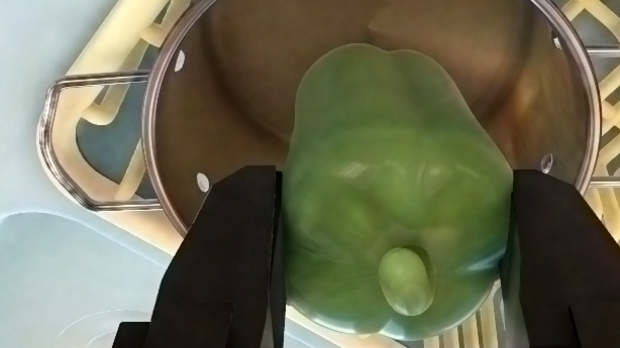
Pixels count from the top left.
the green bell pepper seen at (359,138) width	1.6 in
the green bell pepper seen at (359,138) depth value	5.7 in
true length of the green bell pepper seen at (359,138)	2.3 in
